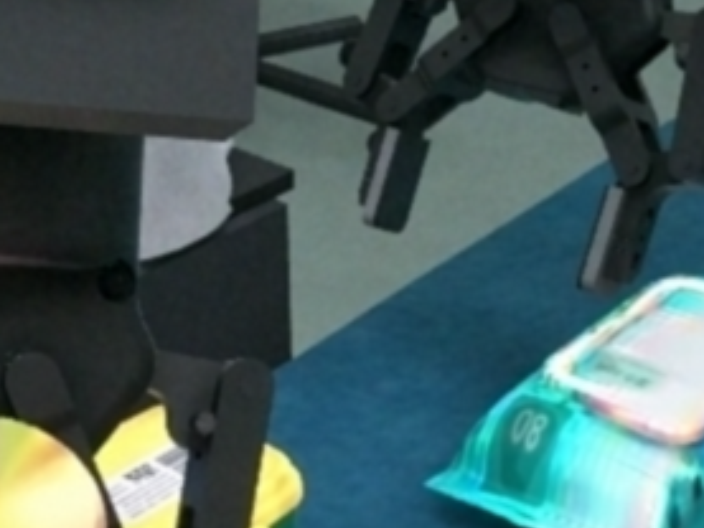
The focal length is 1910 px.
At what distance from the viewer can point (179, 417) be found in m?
0.42

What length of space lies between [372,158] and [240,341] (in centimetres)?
27.8

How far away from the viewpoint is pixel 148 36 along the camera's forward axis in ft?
1.17

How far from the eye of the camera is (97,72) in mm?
352

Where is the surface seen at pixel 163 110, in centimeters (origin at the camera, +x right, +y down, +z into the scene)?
(-3.5, -2.9, 35.5)

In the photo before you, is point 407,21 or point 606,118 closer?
point 606,118

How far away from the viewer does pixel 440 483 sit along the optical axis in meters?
0.73

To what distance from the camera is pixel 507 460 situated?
2.379 ft

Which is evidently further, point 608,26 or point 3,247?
point 608,26

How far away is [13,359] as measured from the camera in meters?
0.40

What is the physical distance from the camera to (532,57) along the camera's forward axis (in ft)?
2.27

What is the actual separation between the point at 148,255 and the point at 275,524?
30.1 cm

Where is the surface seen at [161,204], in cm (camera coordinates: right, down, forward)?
(-9.1, -2.9, 91.6)

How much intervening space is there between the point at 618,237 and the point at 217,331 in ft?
1.12

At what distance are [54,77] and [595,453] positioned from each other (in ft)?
1.32

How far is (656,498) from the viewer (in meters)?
0.69

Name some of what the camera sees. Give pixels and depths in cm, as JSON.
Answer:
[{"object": "teal wet wipes pack", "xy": [649, 437], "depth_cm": 71.4}]
